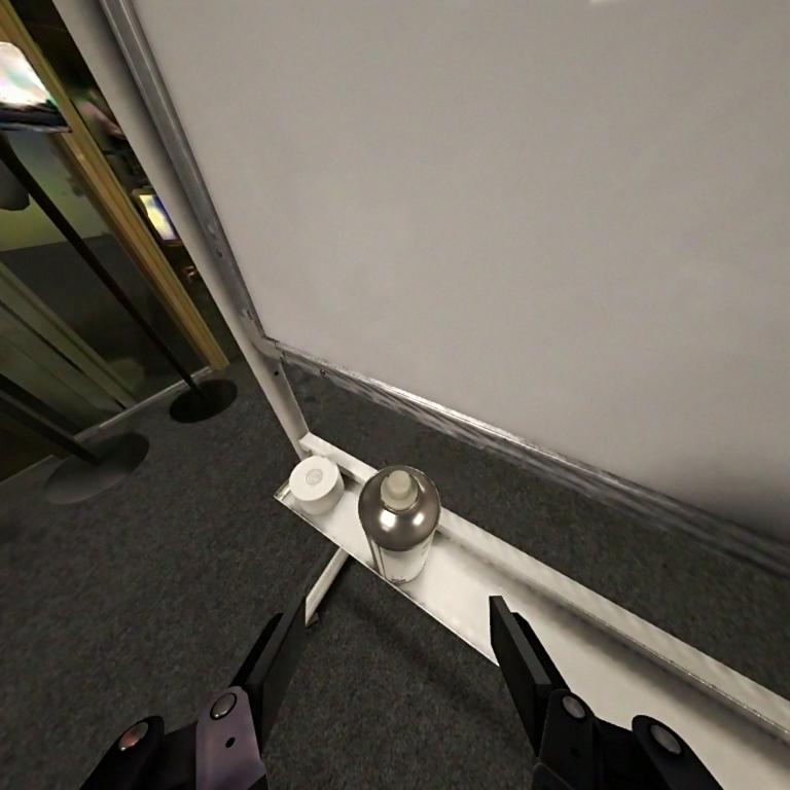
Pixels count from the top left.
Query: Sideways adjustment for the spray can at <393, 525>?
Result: Approximately 0.002 m to the left.
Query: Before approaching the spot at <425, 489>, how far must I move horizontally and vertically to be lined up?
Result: 0.023 m to the right and 0.036 m up.
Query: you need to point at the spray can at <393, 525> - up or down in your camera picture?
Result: Camera frame says up.
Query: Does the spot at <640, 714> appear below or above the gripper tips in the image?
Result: In the image, the spot at <640, 714> is below the gripper tips.
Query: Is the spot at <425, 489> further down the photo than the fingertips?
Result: No.
